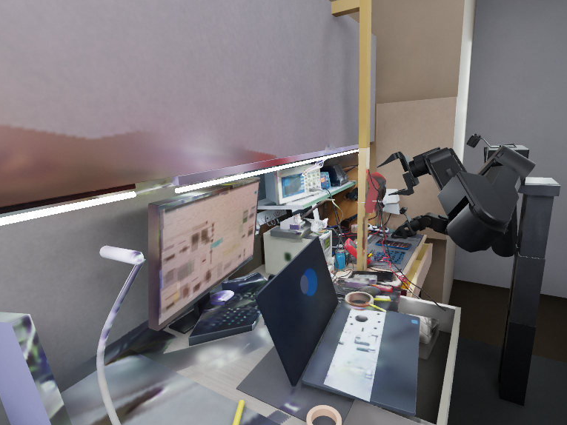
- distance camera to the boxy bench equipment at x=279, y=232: 129 cm
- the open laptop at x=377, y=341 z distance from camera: 88 cm
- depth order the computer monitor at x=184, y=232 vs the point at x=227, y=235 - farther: the point at x=227, y=235
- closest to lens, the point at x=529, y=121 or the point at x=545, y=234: the point at x=545, y=234
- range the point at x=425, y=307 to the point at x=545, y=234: 48 cm
